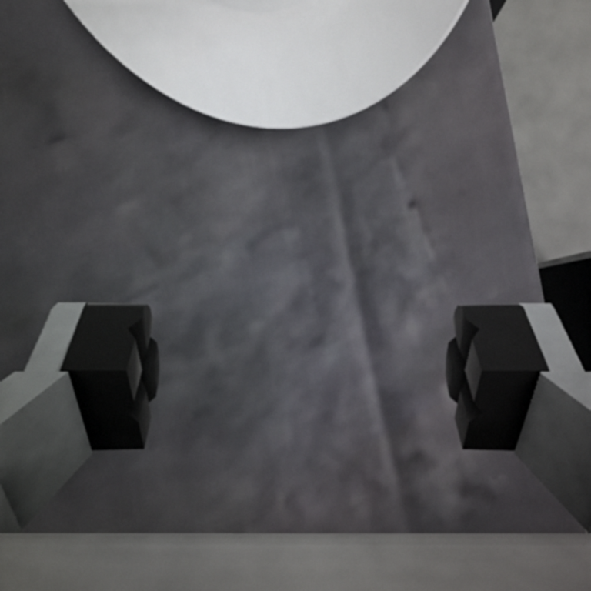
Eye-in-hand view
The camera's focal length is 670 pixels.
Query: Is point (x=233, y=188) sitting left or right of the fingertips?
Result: Left, no doubt.
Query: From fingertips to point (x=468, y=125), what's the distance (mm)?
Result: 193mm in a straight line.
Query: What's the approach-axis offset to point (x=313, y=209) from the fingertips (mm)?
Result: Roughly 153mm ahead of the tips.
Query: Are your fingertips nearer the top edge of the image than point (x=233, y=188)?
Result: No.
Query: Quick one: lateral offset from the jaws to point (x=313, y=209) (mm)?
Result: Probably 6mm right.
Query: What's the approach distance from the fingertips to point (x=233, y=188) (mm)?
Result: Point (x=233, y=188): 160mm.
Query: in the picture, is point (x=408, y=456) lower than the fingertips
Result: Yes.
